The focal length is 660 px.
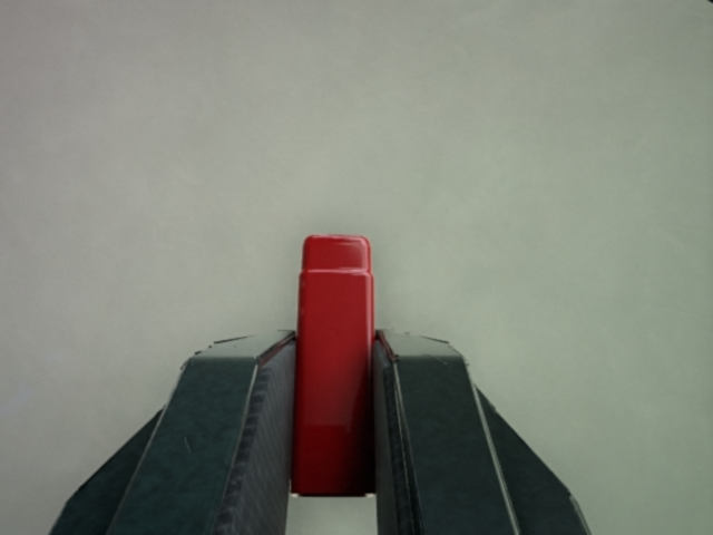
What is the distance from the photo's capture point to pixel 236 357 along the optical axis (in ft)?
0.216

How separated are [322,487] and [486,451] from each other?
34 mm

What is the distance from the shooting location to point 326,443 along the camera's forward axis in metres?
0.083

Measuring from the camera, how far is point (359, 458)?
0.082m

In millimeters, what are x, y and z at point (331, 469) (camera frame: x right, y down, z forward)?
(-3, 25, 81)

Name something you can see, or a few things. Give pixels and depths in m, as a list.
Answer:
- red marker cap (323,459): 0.082 m

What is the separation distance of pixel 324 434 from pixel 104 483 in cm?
3.1

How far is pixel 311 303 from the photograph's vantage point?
0.293 ft

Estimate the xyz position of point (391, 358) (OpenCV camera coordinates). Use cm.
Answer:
(0.4, 0.9, 6.7)

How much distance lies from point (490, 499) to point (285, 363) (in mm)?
36

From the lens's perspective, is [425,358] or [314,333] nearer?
[425,358]

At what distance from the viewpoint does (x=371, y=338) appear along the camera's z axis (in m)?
0.088

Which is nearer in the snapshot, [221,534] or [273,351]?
[221,534]

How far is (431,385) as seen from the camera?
2.39 inches

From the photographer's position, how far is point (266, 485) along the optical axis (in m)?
0.063

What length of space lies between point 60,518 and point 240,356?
21 mm

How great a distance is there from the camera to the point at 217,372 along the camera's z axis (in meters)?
0.063

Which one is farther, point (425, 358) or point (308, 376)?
point (308, 376)
